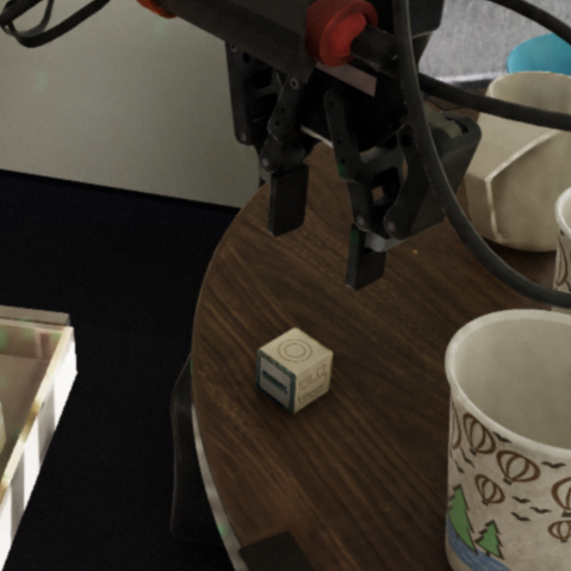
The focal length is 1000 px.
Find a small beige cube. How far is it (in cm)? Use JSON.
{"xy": [291, 366], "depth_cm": 55.0}
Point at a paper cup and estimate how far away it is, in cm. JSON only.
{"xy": [538, 509], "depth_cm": 40.7}
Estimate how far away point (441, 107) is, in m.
0.872
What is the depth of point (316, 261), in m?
0.683
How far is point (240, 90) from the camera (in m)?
0.509
